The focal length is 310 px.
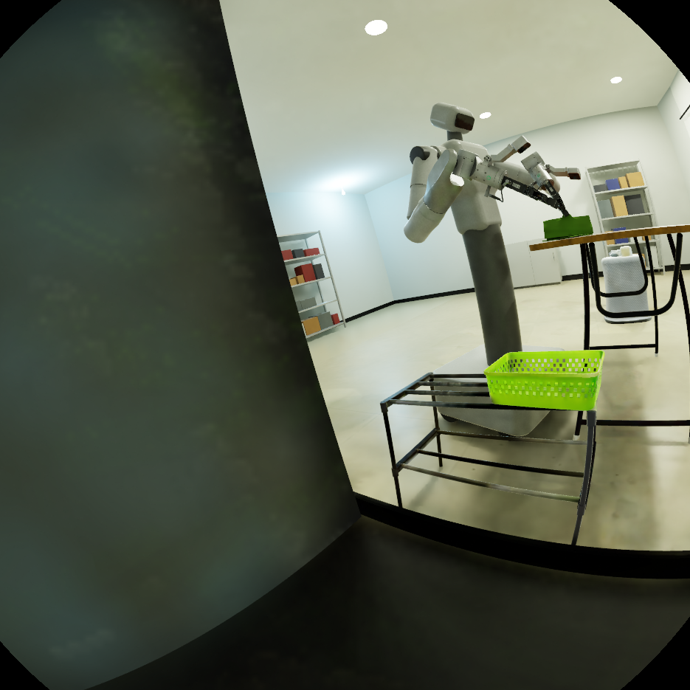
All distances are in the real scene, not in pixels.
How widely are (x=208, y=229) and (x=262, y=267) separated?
16.3cm

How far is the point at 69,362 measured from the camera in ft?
1.325

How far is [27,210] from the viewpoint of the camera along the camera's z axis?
1.051ft

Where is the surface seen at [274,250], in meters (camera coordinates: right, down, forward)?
(-0.179, -0.240, 0.738)

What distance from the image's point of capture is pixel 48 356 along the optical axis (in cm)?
37.2

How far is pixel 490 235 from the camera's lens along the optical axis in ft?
3.446

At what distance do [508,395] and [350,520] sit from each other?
0.638 m

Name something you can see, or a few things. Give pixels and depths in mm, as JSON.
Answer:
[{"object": "green cloth", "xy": [566, 231], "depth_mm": 757}, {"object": "green plastic basket", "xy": [569, 385], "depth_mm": 472}, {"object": "black metal rack", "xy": [580, 505], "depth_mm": 467}]

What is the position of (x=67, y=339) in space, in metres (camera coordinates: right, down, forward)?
(-0.514, -0.012, 0.402)

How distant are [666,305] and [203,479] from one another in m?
1.551

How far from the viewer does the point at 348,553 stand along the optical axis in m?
0.760

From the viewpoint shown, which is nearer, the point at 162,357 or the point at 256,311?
the point at 162,357

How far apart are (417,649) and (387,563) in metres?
0.290

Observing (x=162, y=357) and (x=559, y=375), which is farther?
(x=162, y=357)

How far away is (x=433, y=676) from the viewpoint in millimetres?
330

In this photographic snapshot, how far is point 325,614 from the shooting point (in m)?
0.555

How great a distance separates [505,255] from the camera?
3.552 ft

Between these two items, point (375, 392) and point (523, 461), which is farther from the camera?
point (375, 392)
